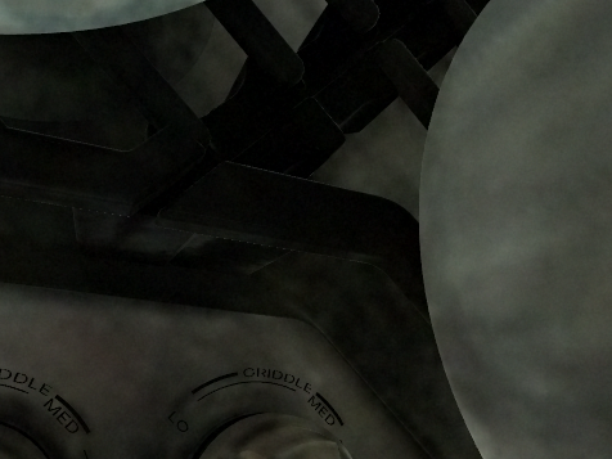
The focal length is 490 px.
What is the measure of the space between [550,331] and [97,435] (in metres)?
0.103

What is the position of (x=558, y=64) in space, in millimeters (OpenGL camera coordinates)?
(39, 25, -85)

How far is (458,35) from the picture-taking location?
0.172m

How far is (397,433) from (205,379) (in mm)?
62

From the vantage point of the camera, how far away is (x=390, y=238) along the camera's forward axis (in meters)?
0.129

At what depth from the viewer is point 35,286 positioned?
119mm

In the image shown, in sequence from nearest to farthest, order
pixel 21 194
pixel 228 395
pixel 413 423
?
pixel 21 194, pixel 228 395, pixel 413 423

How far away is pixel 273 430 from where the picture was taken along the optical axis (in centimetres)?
10.9

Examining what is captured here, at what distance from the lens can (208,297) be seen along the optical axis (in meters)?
0.143

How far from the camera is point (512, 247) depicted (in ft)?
0.280

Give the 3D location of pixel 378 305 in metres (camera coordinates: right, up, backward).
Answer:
(0.029, -0.032, -0.203)

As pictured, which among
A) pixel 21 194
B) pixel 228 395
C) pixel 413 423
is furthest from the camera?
pixel 413 423

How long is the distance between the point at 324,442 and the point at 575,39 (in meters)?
0.083

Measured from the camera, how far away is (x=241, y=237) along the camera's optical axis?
4.59 inches

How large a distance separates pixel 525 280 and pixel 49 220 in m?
0.141

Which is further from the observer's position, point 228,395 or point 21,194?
point 228,395

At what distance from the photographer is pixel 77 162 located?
3.92 inches

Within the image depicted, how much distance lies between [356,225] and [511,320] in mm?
48

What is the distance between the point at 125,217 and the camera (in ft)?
0.372

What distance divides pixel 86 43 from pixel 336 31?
0.073 m

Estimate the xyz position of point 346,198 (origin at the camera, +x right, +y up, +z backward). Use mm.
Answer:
(9, 7, -126)
